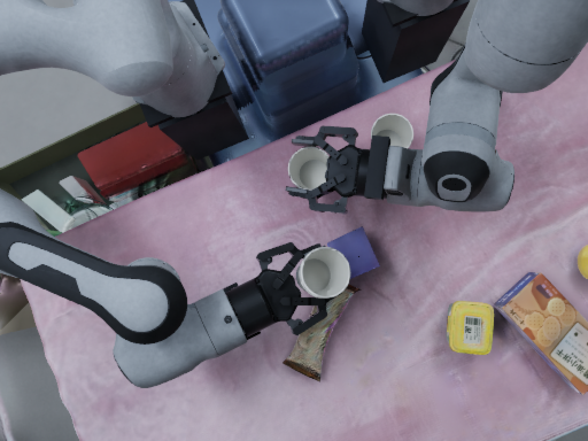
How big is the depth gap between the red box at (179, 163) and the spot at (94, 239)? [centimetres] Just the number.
31.7
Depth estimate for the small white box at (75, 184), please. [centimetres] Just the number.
149.0
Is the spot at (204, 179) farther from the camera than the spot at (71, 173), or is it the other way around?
spot at (71, 173)
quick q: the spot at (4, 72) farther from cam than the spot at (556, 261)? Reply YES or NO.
NO
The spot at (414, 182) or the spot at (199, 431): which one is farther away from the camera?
spot at (199, 431)
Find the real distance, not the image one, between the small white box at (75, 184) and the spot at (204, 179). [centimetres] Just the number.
56.8
